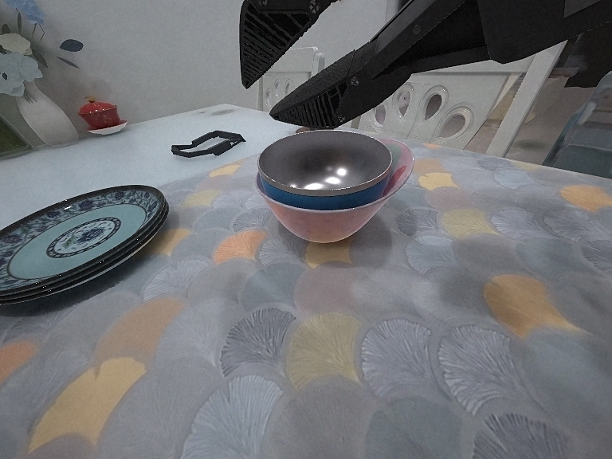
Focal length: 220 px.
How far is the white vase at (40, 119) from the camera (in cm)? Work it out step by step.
Actual size ≈ 9.5 cm
Opposite edges: (31, 128), (57, 105)
Size in pixels = √((57 − 31)² + (128 − 105)²) = 35 px
Distance from the camera = focal length × actual size / size in pixels = 220 × 9.5 / 35 = 59.7 cm
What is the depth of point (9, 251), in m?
0.237
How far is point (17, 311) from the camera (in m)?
0.198
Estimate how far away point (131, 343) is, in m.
0.166
